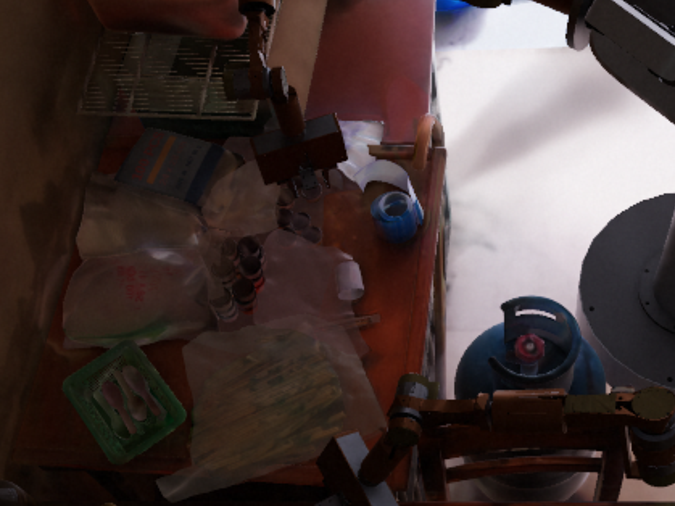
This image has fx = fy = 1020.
Input: Estimate depth: the green plastic basket @ x=129, y=350. (Unit: cm) Round it. Leave out the unit.
Output: 183
Input: Estimate depth: the white plastic bag @ x=102, y=298. (Unit: cm) Round it. Leave out the unit.
Output: 184
Input: Estimate depth: the flat plastic bag @ x=276, y=305. (Unit: cm) Round it. Leave out the unit.
Output: 185
